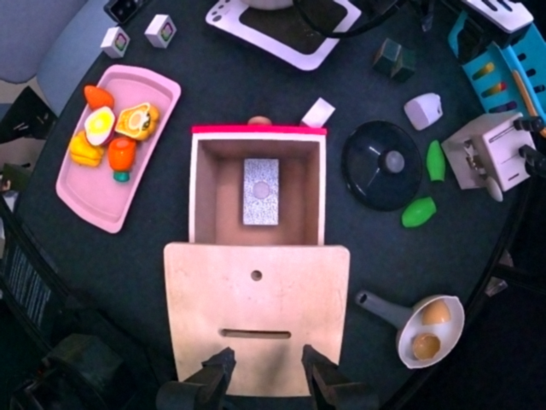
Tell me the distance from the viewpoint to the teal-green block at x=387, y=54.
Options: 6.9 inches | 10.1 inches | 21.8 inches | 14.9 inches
10.1 inches

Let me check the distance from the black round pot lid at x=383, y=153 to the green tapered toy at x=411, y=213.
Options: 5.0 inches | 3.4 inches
3.4 inches

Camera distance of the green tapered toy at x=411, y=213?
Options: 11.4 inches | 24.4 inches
11.4 inches

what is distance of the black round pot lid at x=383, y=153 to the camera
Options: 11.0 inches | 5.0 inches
11.0 inches

